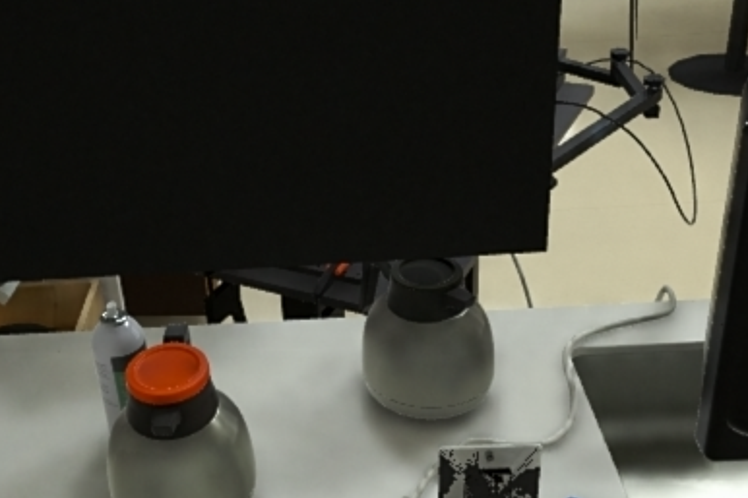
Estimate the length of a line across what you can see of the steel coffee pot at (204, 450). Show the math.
Actual size ≈ 16.1 cm
Edges: (108, 478), (253, 447)
Size in the image = √((253 − 108)² + (478 − 447)²) = 148 px
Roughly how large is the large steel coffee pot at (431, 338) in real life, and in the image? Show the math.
Actual size ≈ 16.2 cm
Edges: (362, 340), (493, 340)
Size in the image = 493 − 362 = 131 px
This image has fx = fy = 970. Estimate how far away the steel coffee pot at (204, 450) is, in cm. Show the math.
Depth = focal length × actual size / size in the image = 970 × 16.1 / 148 = 105.5 cm
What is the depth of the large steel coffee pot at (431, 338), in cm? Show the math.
Depth = focal length × actual size / size in the image = 970 × 16.2 / 131 = 120.0 cm
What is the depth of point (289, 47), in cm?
56.7
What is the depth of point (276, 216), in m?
0.62
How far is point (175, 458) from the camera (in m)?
1.01
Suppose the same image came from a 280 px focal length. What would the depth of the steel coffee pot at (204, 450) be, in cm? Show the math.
Depth = focal length × actual size / size in the image = 280 × 16.1 / 148 = 30.5 cm
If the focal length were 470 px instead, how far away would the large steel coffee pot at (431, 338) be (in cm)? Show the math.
Depth = focal length × actual size / size in the image = 470 × 16.2 / 131 = 58.1 cm
